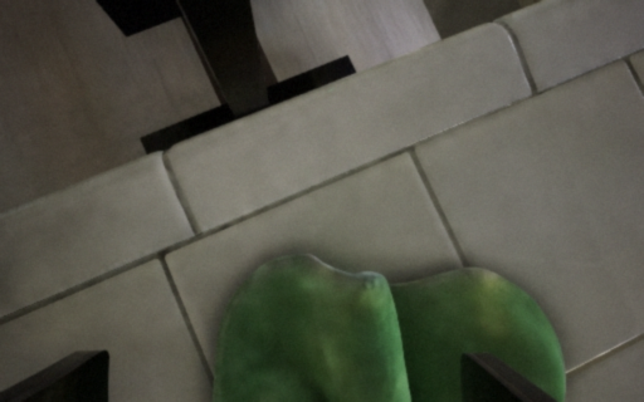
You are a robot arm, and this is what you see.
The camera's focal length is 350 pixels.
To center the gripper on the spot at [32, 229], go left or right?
left
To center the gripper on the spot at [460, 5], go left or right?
right
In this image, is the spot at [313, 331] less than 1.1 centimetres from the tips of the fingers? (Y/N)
N
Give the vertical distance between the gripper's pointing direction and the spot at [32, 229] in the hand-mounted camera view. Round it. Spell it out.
up four centimetres
